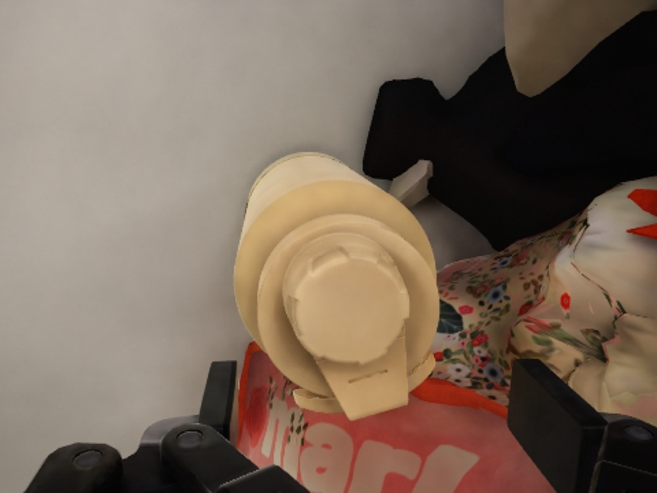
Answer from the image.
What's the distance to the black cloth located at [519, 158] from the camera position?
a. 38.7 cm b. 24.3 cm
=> a
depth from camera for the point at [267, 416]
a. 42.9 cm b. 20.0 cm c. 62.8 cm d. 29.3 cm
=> a
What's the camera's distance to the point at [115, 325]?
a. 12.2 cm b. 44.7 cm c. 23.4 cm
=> b
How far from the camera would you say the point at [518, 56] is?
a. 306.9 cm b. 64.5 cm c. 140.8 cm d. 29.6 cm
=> d
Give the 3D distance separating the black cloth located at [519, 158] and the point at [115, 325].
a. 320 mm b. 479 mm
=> a
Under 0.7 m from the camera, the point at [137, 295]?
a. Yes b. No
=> a
